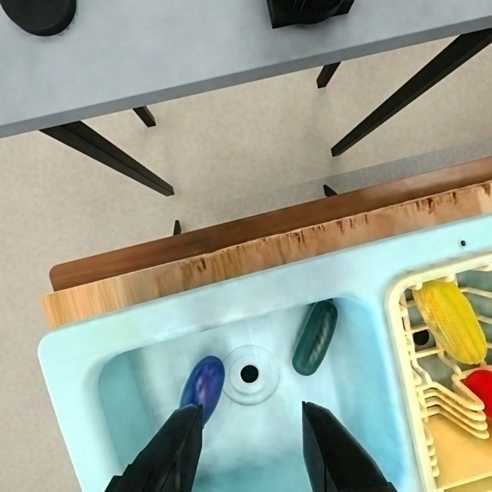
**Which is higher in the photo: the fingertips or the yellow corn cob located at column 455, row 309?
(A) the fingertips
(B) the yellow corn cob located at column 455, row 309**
B

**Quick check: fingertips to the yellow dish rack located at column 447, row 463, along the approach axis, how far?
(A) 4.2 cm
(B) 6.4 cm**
B

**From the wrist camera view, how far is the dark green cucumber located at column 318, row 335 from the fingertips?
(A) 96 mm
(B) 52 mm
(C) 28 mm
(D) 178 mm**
A

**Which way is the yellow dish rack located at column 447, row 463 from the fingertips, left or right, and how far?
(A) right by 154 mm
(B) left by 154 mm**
A

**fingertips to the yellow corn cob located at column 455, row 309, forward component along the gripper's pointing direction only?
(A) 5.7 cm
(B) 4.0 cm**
A

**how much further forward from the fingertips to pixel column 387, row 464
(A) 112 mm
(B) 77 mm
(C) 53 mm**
B

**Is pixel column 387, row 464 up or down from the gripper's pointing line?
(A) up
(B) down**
B

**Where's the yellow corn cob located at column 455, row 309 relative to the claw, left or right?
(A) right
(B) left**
A

